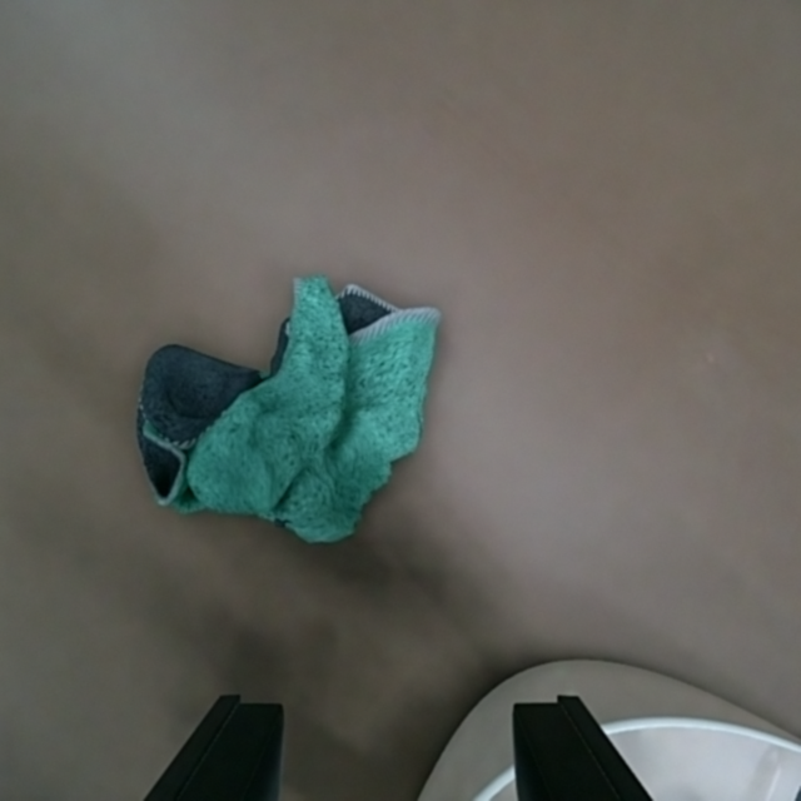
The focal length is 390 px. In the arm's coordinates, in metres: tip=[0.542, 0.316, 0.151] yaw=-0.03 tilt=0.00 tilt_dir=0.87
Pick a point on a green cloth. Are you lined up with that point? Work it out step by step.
Green cloth: pixel (358, 366)
Spot straight below the gripper: (399, 580)
Gap right in the image: about -0.020 m
Gap up in the image: about 0.104 m
Image right, in the arm's axes = (cos(yaw), sin(yaw)) = (cos(-0.03), sin(-0.03)) = (1.000, -0.030)
Image up, in the arm's axes = (-sin(yaw), cos(yaw)) = (0.030, 1.000)
Move = gap right * image right + gap up * image up = -0.020 * (1.000, -0.030) + 0.104 * (0.030, 1.000) = (-0.017, 0.105) m
Goal = tip + move = (0.542, 0.316) + (-0.017, 0.105) = (0.525, 0.421) m
Distance to move = sqrt((-0.017)^2 + 0.105^2) = 0.106 m
Lined up (within 0.02 m)? 0.106 >= 0.02, so no
